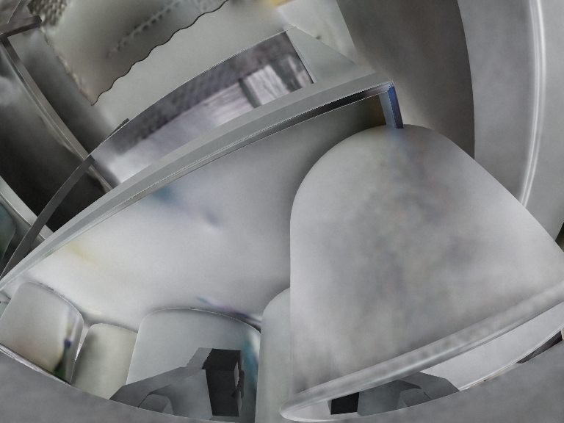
Tell me whether the spot at column 76, row 279 is left or right of the end effector.
Answer:
Left
Would you say the spot at column 103, row 334 is left or right of the gripper?
Answer:
Left
If I'm the end effector, what's the offset to the spot at column 546, row 150 from my fingertips? Give it in centimeters.
Answer:
Right by 14.8 cm / up by 8.8 cm / forward by 0.6 cm
